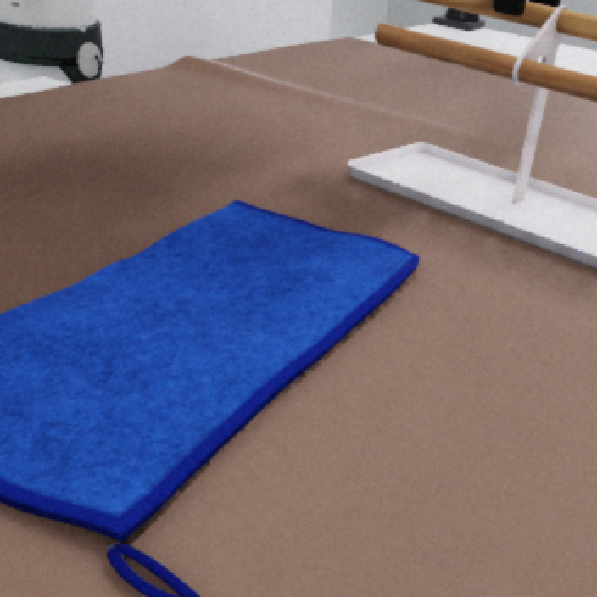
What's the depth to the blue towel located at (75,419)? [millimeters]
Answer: 336 mm.
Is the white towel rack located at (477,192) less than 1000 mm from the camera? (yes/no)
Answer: Yes.
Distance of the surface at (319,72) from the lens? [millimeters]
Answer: 973 mm.
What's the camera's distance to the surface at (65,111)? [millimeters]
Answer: 752 mm.
